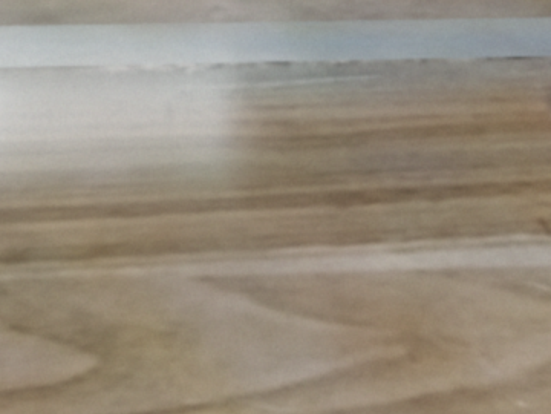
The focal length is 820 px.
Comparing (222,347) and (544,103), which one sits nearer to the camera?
(222,347)

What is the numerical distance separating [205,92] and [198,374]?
8.8 centimetres

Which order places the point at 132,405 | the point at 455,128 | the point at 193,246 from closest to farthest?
the point at 132,405
the point at 193,246
the point at 455,128

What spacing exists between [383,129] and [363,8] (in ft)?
0.172

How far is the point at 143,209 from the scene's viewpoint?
0.698 ft

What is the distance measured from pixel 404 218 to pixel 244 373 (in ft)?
0.200

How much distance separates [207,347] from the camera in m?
0.191

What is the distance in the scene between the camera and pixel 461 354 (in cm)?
19.5

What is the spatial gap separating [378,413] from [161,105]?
0.106 metres

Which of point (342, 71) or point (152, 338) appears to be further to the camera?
point (342, 71)

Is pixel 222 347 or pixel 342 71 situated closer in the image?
pixel 222 347

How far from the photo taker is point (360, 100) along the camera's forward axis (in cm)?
24.1

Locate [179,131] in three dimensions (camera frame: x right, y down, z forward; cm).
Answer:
(-2.7, -2.1, 22.9)

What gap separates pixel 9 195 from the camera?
212 millimetres

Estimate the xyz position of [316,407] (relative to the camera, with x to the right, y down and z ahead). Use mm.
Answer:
(9, 44, 184)

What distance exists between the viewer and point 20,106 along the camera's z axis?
0.757 feet

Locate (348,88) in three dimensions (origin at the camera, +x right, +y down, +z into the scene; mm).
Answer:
(22, -35, 244)

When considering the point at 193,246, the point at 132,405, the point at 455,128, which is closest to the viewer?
the point at 132,405

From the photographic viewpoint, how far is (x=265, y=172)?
22.3 centimetres

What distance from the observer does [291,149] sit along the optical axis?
22.8 cm

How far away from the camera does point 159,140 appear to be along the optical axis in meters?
0.227

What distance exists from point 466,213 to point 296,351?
62 millimetres

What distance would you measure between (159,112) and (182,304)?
0.062 m
